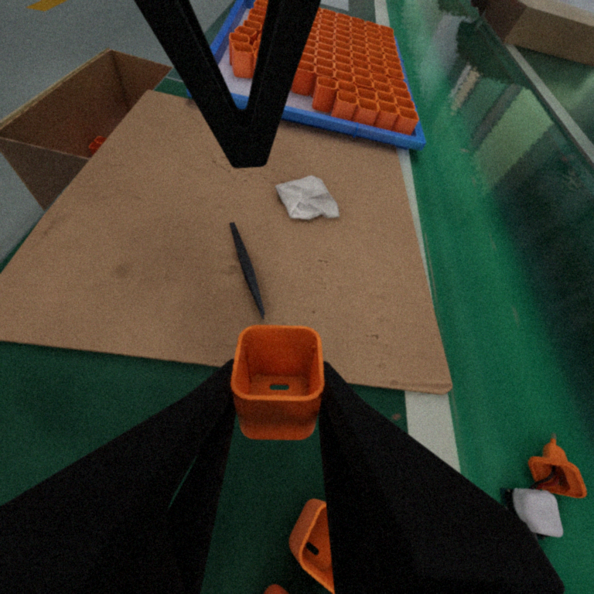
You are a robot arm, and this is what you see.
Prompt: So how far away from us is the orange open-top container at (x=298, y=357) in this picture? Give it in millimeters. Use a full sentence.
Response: Seen from the camera, the orange open-top container at (x=298, y=357) lies at a depth of 126 millimeters.

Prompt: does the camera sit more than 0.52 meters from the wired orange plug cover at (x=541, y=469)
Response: no

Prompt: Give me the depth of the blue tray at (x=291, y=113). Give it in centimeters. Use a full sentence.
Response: The distance between the lens and the blue tray at (x=291, y=113) is 40.6 centimeters.

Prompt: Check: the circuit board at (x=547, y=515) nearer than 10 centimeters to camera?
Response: no

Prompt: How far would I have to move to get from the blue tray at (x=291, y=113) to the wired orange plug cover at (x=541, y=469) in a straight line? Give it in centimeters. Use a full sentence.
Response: A string stretched from the blue tray at (x=291, y=113) to the wired orange plug cover at (x=541, y=469) would measure 48.2 centimeters.

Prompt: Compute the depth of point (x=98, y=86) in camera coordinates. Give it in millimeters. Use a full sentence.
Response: Relative to the camera, point (x=98, y=86) sits at a depth of 874 millimeters.

